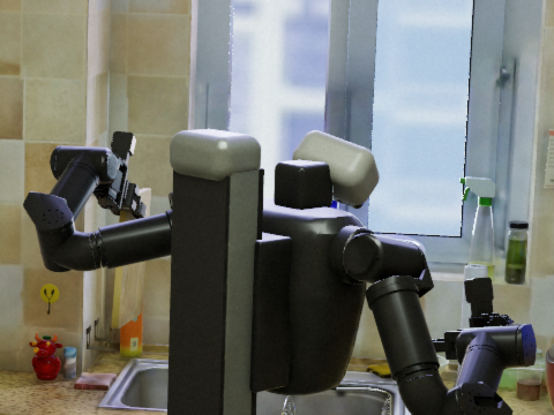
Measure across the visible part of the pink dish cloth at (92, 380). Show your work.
True size ≈ 8.0 cm
Opposite edges: (77, 380), (111, 382)
Size in the image = sqrt((111 - 77)^2 + (382 - 380)^2) = 34 px
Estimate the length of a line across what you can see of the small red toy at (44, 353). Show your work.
True size ≈ 10.4 cm
Opposite edges: (43, 380), (46, 335)
Size in the image = sqrt((46 - 43)^2 + (380 - 335)^2) = 45 px
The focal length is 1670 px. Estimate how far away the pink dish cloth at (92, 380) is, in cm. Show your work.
Distance from the camera = focal length * true size / size in the image = 1670 * 8.0 / 34 = 392.9 cm
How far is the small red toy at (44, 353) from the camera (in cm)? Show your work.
Distance from the camera = focal length * true size / size in the image = 1670 * 10.4 / 45 = 386.0 cm
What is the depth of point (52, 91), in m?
3.867
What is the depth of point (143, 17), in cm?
407.5
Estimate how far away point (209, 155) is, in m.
2.908
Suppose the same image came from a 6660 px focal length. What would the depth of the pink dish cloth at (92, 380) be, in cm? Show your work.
Distance from the camera = focal length * true size / size in the image = 6660 * 8.0 / 34 = 1567.1 cm
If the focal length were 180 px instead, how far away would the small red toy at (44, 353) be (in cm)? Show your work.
Distance from the camera = focal length * true size / size in the image = 180 * 10.4 / 45 = 41.6 cm
